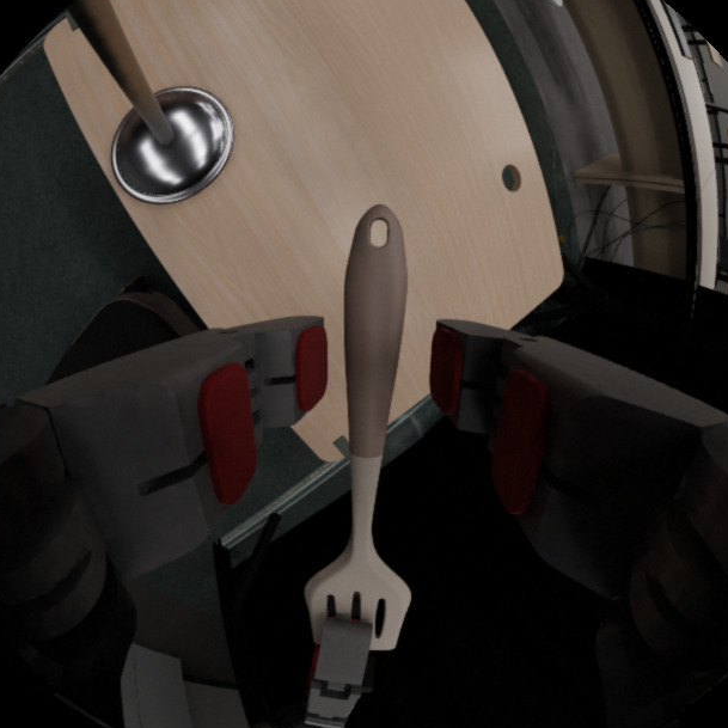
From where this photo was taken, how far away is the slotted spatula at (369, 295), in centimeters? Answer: 13.1 centimeters.
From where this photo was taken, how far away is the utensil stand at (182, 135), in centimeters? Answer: 24.6 centimeters.
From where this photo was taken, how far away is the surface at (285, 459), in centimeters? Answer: 127.8 centimeters.
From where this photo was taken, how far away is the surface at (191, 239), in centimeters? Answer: 31.4 centimeters.
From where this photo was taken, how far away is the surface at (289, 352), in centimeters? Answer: 10.6 centimeters.
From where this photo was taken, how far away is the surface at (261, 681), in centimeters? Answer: 84.0 centimeters.
